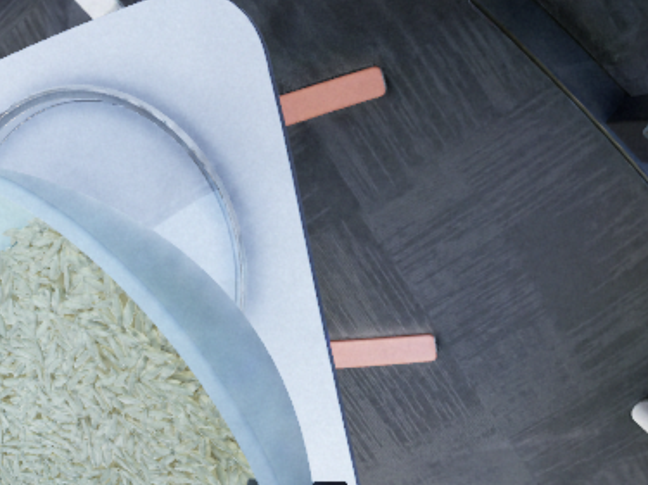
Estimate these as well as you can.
**Need depth of the surface at <591, 4> from the camera. Don't use digits.**
Seventy-six centimetres

**How far back from the lens is the surface at <140, 354>? Don't use digits.**
Fourteen centimetres

**What's the distance to the surface at <156, 321> from the camera position? Don't use digits.**
Eight centimetres

**hey which is further back, the surface at <588, 275> or the surface at <25, 100>**
The surface at <588, 275>

**what is distance of the surface at <222, 168> to the camera
Don't use digits.**
Twenty-five centimetres

**Estimate depth: the surface at <19, 78>. Don't use digits.**
Twenty-six centimetres

